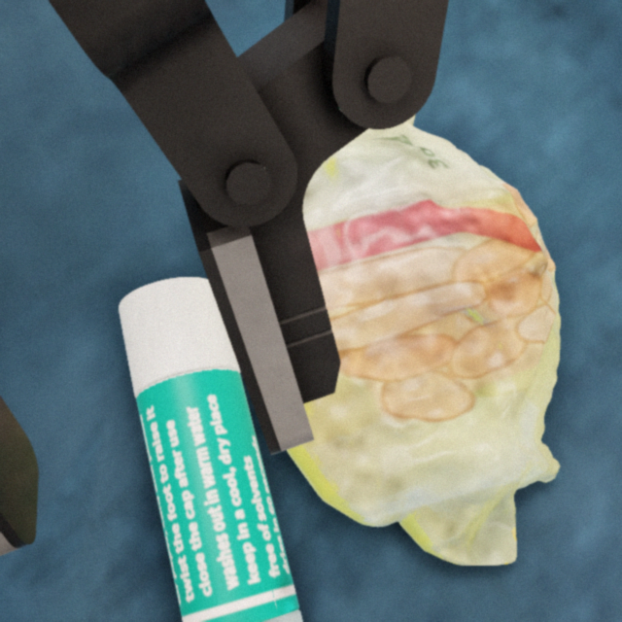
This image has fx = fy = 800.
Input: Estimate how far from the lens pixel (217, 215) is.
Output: About 0.091 m
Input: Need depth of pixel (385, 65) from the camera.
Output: About 0.086 m
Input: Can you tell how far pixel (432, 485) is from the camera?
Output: About 0.179 m
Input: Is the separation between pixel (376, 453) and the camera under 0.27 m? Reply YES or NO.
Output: YES
